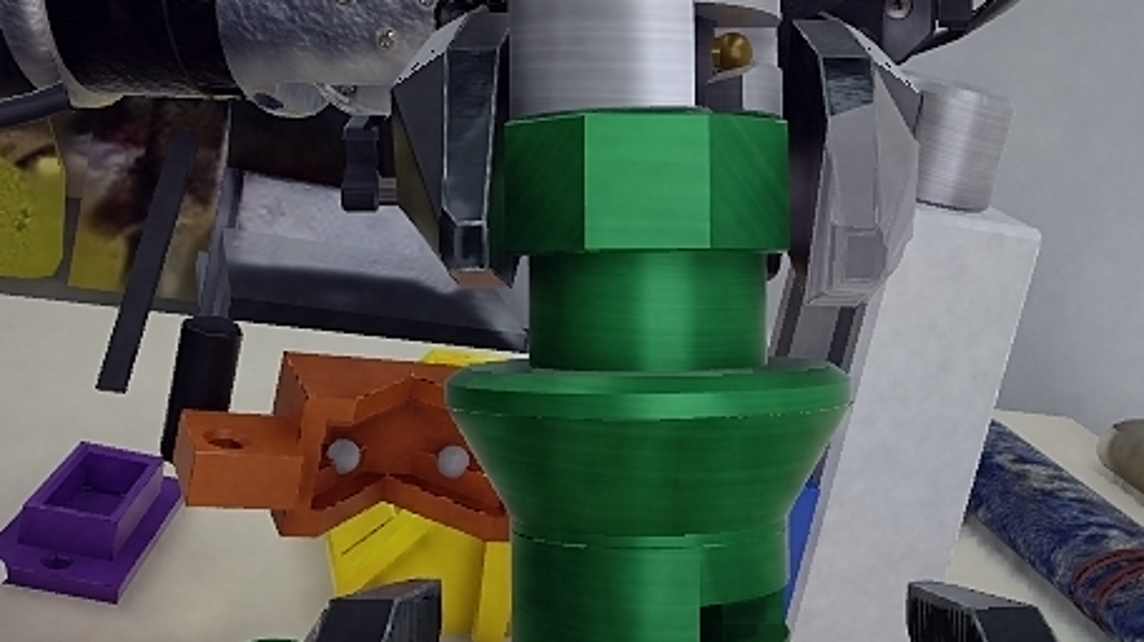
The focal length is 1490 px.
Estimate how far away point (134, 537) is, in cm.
58.0
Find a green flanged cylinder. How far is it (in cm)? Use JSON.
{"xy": [646, 369], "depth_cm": 15.0}
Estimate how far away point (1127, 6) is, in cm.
112.2
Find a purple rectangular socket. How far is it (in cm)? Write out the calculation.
Location: (94, 540)
Edges: (36, 489), (144, 561)
Apparent size = √((144 - 36)² + (561 - 489)²) = 130 px
True size ≈ 4.9 cm
Depth = focal length × true size / apparent size = 1490 × 4.9 / 130 = 56.2 cm
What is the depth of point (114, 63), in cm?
32.7
